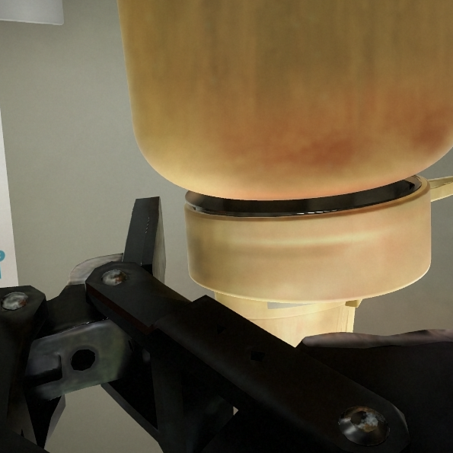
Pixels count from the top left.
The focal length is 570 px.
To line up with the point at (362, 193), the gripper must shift right.
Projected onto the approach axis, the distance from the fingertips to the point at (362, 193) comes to 12 mm.
